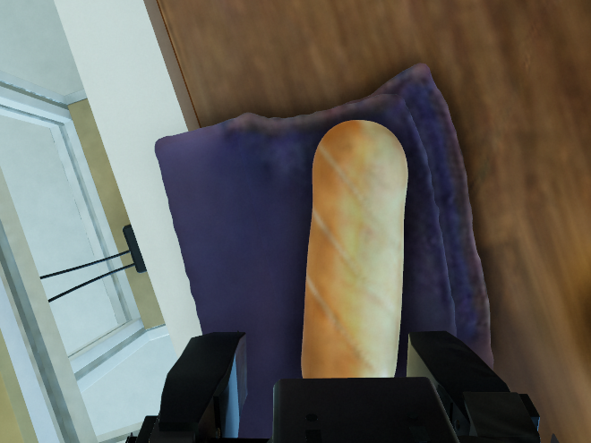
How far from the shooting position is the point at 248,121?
0.208m

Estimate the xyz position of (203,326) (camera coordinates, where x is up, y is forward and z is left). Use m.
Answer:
(-0.039, 0.215, 0.034)

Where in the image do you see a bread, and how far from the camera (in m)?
(356, 175), 0.182 m

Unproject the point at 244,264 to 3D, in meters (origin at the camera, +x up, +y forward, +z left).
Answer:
(-0.016, 0.210, 0.018)

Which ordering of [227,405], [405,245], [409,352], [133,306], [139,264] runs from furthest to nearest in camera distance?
1. [133,306]
2. [139,264]
3. [405,245]
4. [409,352]
5. [227,405]

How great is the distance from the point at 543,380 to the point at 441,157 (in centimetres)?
9.4

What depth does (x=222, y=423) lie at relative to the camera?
14.0 cm

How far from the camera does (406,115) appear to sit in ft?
0.676

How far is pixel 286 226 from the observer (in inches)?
8.23

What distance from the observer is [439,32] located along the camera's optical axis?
8.50 inches

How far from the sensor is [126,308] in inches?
34.24

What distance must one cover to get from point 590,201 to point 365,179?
3.72 inches

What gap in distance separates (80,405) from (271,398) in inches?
2.92

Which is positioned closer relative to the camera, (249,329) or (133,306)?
(249,329)

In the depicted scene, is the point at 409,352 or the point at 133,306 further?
the point at 133,306

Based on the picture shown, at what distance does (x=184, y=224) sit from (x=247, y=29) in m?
0.077

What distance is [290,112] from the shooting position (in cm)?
22.0

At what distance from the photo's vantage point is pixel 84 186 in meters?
0.867
